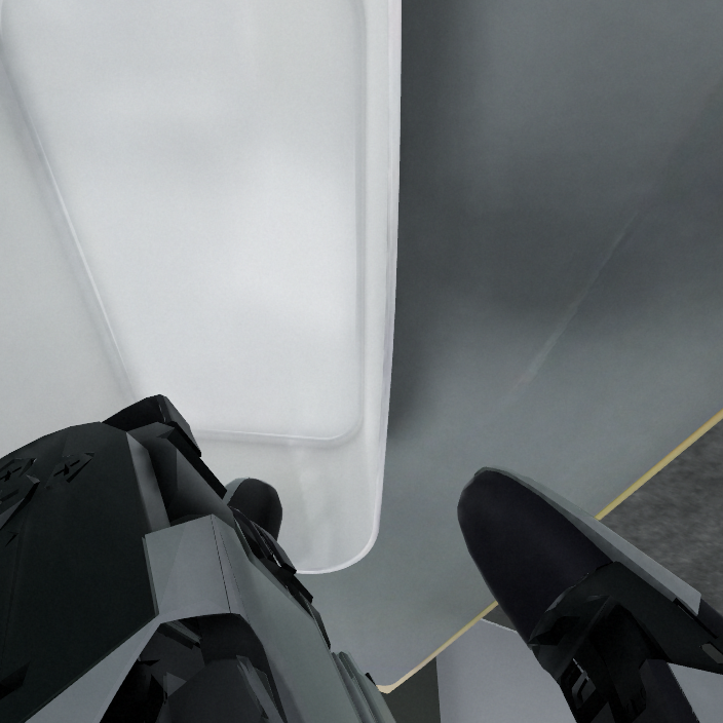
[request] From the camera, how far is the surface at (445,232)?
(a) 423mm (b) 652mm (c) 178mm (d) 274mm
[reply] (c)
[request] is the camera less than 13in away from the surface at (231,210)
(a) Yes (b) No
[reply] (a)
